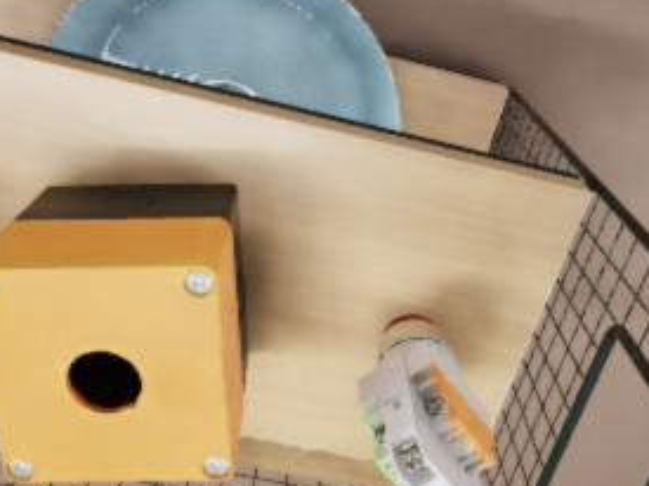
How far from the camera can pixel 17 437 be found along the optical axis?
0.224 meters

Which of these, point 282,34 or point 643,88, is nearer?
point 282,34

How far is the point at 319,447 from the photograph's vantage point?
12.17 inches

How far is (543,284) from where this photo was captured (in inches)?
10.84

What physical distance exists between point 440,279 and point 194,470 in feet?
0.360

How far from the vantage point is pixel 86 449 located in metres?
0.226

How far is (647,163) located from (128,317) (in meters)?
0.335

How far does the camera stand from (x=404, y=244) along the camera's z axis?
0.878ft

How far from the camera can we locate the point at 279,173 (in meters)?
0.255

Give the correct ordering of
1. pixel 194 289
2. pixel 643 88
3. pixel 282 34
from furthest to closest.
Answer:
1. pixel 643 88
2. pixel 282 34
3. pixel 194 289

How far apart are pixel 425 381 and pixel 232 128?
10.5 cm

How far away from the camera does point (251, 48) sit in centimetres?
36.8

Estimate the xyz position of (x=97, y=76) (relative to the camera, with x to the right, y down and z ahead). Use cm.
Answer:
(-7.5, -5.5, 23.9)

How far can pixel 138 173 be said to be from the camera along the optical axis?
255 mm

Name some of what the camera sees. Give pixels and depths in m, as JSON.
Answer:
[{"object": "push button", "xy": [407, 421], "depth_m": 0.217}]

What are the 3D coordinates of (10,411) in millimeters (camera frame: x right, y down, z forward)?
(-93, 50, 219)

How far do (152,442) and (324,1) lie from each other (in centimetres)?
22.6
